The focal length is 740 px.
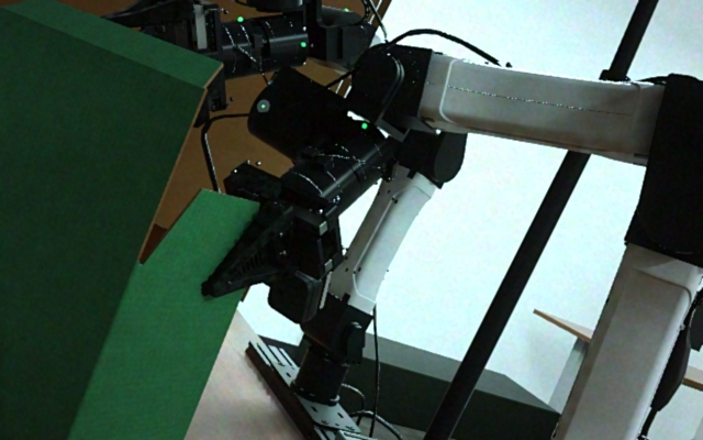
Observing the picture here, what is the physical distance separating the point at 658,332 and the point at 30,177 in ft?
1.541

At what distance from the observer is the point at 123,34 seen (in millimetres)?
542

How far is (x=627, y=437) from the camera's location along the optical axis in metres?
0.531

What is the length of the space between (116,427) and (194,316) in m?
0.094

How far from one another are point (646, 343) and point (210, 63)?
0.365 meters

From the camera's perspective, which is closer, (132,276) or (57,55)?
(132,276)

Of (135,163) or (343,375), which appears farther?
(343,375)

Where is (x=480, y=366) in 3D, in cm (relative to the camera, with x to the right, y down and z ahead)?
(13.7, 15.6, 78.6)

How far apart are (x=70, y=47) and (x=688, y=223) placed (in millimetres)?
458

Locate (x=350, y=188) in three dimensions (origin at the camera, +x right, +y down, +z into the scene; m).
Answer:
(0.000, -0.026, 0.612)

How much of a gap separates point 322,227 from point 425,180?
444mm

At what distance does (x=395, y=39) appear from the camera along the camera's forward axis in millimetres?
600

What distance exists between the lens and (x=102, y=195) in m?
0.506

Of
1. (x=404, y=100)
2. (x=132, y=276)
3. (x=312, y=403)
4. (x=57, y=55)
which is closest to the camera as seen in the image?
(x=132, y=276)

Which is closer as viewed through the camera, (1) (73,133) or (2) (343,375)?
(1) (73,133)

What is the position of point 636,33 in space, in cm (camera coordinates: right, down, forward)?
(29.9, -19.6, 77.8)

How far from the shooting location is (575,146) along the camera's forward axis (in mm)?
577

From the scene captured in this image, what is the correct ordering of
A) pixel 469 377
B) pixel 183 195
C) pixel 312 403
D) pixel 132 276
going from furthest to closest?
pixel 183 195, pixel 312 403, pixel 469 377, pixel 132 276

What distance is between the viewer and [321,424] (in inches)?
36.03

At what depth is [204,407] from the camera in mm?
887

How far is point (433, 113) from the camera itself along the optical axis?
0.599 meters

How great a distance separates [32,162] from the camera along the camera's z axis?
1.796 feet

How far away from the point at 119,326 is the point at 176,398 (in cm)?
10.6
